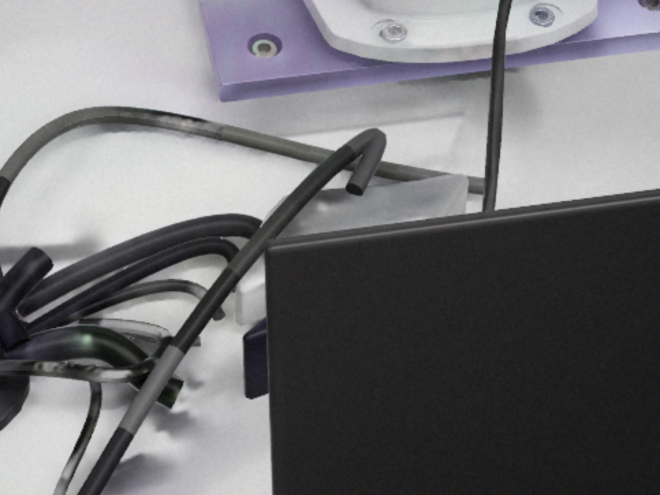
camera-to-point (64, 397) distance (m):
1.187
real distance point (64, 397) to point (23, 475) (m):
0.045
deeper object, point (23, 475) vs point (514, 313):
point (23, 475)
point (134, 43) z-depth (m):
1.331
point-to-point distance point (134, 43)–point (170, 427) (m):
0.238
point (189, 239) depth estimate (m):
1.230
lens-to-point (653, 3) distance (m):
1.355
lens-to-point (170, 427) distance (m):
1.179
